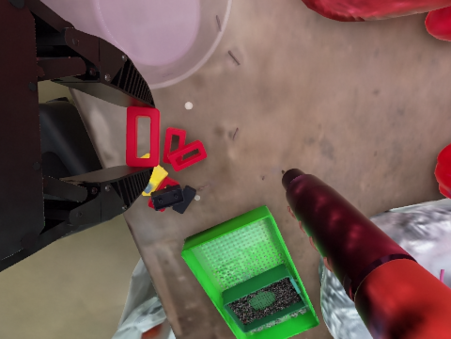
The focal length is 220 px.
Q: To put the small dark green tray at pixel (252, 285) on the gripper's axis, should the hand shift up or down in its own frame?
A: down
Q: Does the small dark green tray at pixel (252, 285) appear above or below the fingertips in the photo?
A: below
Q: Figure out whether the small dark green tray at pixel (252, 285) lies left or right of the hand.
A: right
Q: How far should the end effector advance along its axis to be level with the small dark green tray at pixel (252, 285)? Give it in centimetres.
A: 17
